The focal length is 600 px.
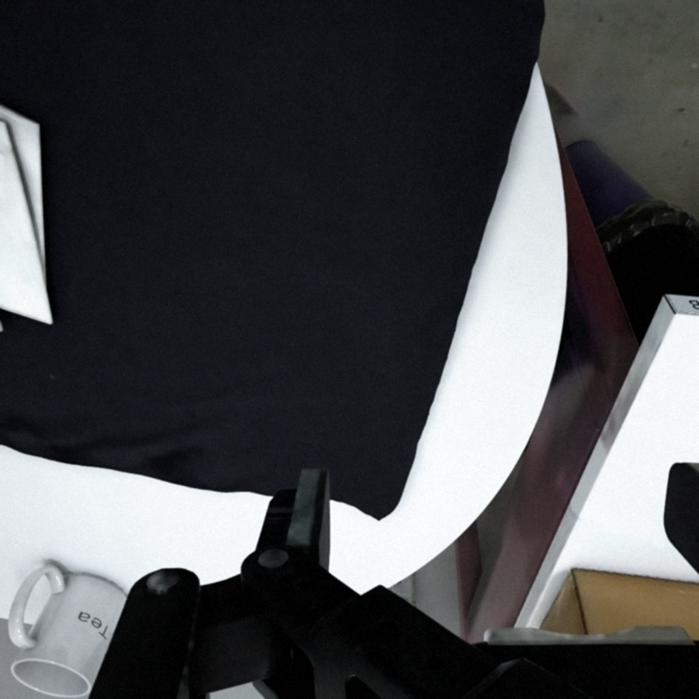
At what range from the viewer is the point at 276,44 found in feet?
1.032

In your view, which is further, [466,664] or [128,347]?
[128,347]

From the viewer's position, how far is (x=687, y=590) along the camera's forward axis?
557 mm

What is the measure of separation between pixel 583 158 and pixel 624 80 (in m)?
0.148

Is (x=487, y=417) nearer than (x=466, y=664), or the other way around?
(x=466, y=664)

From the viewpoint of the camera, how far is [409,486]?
520mm

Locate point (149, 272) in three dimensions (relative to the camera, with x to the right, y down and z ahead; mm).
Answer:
(-137, -52, 409)

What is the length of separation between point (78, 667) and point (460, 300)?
0.528m

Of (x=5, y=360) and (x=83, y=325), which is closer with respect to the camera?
(x=83, y=325)

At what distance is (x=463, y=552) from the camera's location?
3.514 ft

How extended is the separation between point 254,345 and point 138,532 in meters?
0.288

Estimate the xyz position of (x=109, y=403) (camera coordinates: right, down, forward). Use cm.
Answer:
(-19.6, 4.4, 48.9)

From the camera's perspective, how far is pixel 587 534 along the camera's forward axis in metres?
0.540

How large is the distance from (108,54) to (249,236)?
125 mm

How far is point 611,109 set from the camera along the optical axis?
1.010 metres

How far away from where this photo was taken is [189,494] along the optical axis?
1.831 feet

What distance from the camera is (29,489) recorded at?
0.578 meters
